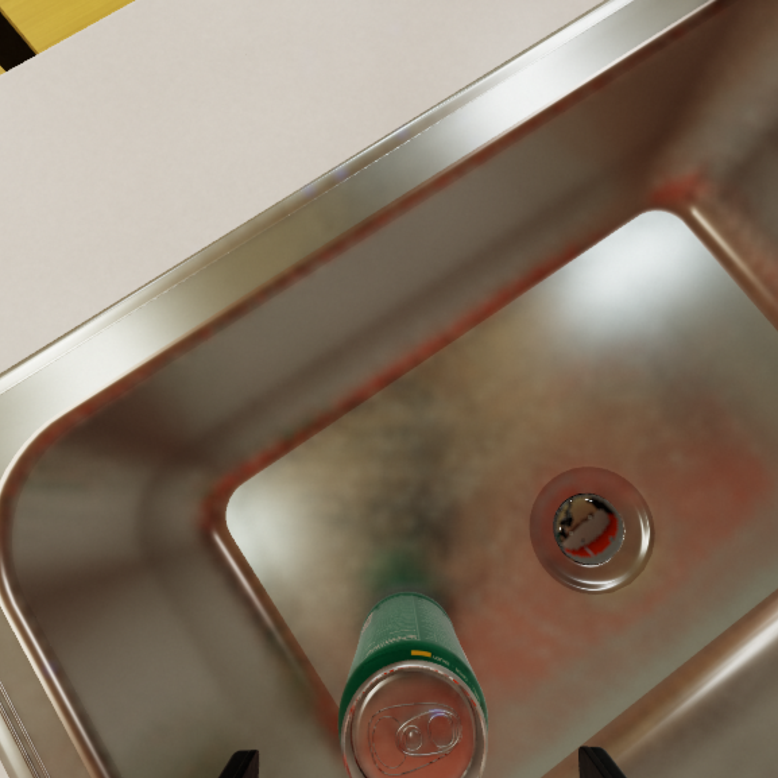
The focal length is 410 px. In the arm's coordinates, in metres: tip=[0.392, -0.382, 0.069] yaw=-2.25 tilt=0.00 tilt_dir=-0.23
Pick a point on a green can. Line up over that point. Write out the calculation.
Green can: pixel (411, 734)
Spot straight below the gripper: (414, 712)
Gap right in the picture ≈ -0.001 m
Gap up in the picture ≈ -0.006 m
Picture right, in the arm's axes = (cos(yaw), sin(yaw)) = (cos(-2.25), sin(-2.25)) = (-0.628, -0.778)
Picture up, in the arm's axes = (-sin(yaw), cos(yaw)) = (0.778, -0.628)
Move = gap right × picture right + gap up × picture up = -0.001 × (-0.628, -0.778) + (-0.006) × (0.778, -0.628) = (-0.004, 0.005) m
Goal = tip + move = (0.392, -0.382) + (-0.004, 0.005) = (0.388, -0.377) m
Length of the move = √((-0.004)² + 0.005²) = 0.006 m
Lined up to begin with (within 0.02 m)? 0.006 < 0.02, so yes
